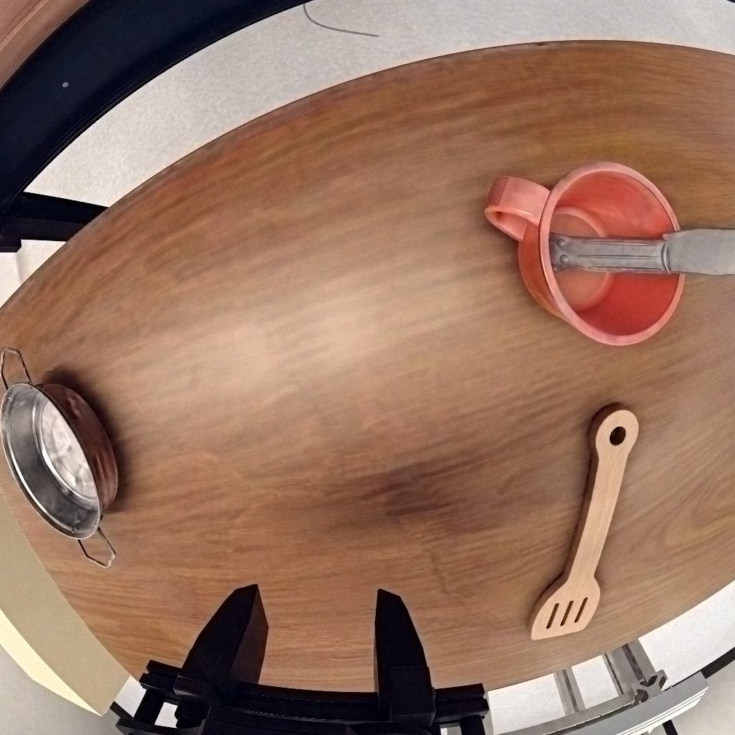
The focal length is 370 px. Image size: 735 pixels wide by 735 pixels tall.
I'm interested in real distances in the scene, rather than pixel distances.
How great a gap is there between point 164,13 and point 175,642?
0.50 metres

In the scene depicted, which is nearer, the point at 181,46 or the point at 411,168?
the point at 411,168

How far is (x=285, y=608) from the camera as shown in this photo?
187 millimetres

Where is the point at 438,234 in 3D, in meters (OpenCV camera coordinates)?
(0.028, -0.053, 0.138)

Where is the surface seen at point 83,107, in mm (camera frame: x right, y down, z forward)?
(-265, -244, 210)

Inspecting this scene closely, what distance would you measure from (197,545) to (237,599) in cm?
10.4

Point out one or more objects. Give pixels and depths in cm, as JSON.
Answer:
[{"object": "wooden spatula", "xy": [573, 610], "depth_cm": 16.2}, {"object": "silver pot", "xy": [60, 433], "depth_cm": 17.6}, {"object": "grey knife", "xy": [697, 242], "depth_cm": 8.1}]

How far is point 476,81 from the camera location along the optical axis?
0.12 m

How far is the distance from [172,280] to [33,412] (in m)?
0.15

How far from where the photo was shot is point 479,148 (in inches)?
5.06

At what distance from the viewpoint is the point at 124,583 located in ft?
0.67

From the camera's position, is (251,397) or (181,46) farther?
(181,46)

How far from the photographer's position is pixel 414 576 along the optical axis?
0.17 metres

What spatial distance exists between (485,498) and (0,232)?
0.61 m

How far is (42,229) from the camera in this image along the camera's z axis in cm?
35.8

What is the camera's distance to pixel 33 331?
166mm

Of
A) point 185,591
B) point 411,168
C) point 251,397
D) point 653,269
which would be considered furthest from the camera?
point 185,591

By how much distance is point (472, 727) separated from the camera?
0.199 ft
